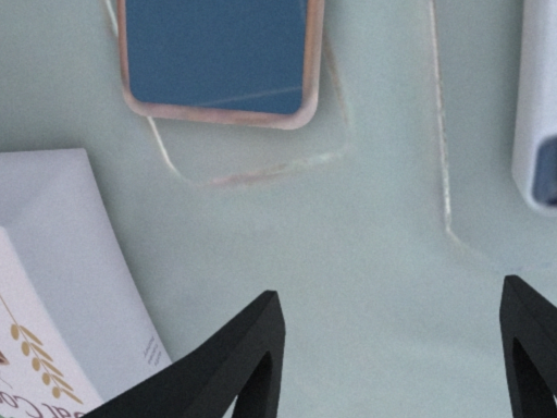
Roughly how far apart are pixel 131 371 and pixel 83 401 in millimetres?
33

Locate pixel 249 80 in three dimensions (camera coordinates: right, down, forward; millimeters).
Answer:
(-12, -47, 176)

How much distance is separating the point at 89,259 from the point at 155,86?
0.091 metres

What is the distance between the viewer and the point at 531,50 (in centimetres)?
14.1

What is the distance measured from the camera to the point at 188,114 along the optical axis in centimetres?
18.9

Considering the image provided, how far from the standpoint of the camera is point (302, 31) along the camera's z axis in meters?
0.162

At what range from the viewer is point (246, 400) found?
104 mm

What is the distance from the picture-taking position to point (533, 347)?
0.078m

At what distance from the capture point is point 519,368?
91 millimetres

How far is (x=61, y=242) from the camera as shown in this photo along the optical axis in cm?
20.2

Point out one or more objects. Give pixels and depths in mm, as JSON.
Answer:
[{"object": "blue phone", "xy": [238, 49], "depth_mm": 170}]

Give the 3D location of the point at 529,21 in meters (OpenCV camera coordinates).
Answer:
(0.085, -0.064, 0.140)

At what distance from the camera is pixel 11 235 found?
0.558 feet
